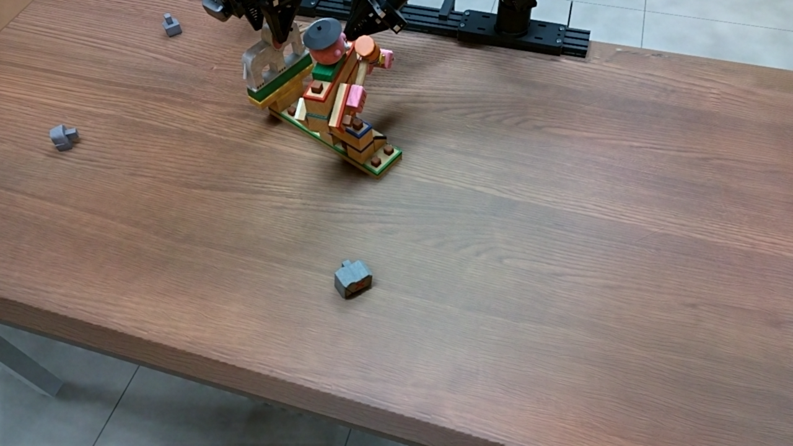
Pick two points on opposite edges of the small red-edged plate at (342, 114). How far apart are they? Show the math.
Real size ≈ 6.7 cm
Edges: (338, 132), (350, 86)
Size in the image = √((350 - 338)² + (132 - 86)²) = 48 px
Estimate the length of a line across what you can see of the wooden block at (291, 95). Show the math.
Real size ≈ 6.6 cm
Edges: (273, 109), (303, 87)
Size in the image = √((303 - 273)² + (109 - 87)²) = 37 px
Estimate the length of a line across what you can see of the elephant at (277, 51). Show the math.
Real size ≈ 12.2 cm
Edges: (243, 77), (300, 35)
Size in the image = √((300 - 243)² + (77 - 35)²) = 71 px
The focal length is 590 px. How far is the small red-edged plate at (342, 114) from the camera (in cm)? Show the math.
Distance = focal length × real size / size in the image = 590 × 6.7 / 48 = 82.4 cm
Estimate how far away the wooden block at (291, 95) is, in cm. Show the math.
Distance = focal length × real size / size in the image = 590 × 6.6 / 37 = 105.2 cm
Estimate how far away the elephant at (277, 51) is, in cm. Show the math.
Distance = focal length × real size / size in the image = 590 × 12.2 / 71 = 101.4 cm
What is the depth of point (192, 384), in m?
1.533
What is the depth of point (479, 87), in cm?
107.3
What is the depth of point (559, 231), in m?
0.882
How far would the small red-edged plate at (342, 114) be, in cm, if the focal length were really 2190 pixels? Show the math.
Distance = focal length × real size / size in the image = 2190 × 6.7 / 48 = 305.7 cm
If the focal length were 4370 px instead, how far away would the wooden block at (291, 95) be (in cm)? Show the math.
Distance = focal length × real size / size in the image = 4370 × 6.6 / 37 = 779.5 cm
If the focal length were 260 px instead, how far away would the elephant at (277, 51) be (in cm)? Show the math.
Distance = focal length × real size / size in the image = 260 × 12.2 / 71 = 44.7 cm
